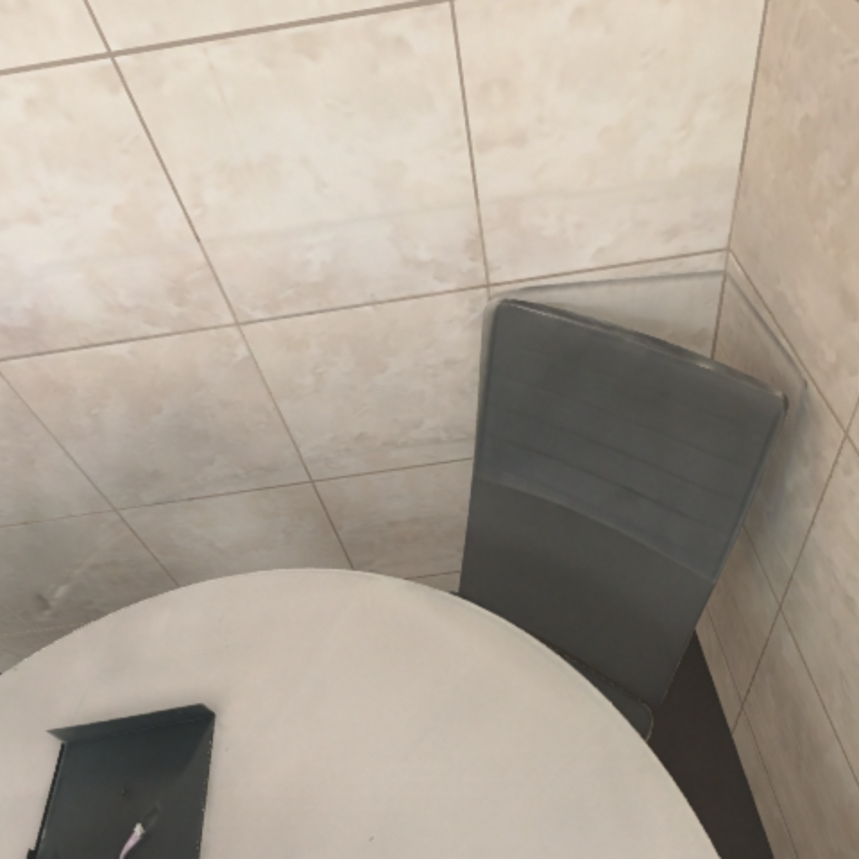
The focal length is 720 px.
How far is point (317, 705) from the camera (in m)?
0.813
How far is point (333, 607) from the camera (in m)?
0.897
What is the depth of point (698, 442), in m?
0.914
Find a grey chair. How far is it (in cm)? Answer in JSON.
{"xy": [655, 471], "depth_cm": 96.5}
